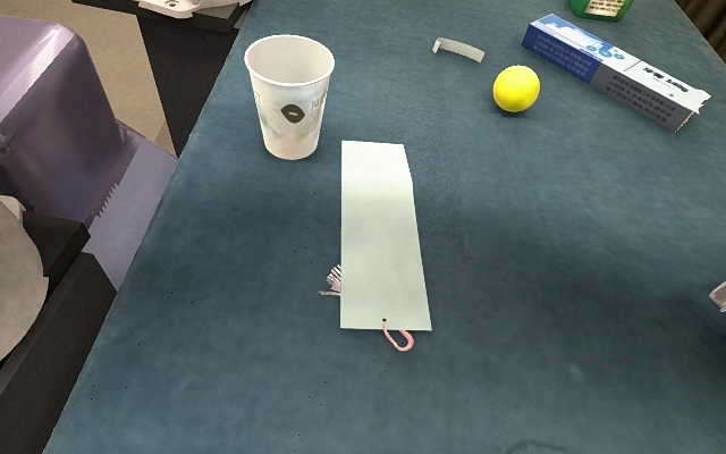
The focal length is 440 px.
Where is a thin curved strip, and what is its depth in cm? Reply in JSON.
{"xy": [474, 52], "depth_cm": 58.3}
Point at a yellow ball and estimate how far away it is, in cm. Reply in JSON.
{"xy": [524, 86], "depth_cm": 48.7}
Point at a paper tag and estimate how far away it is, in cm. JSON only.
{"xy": [387, 250], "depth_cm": 37.8}
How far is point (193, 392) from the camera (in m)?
0.291
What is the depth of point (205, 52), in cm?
60.5
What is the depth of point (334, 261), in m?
0.367
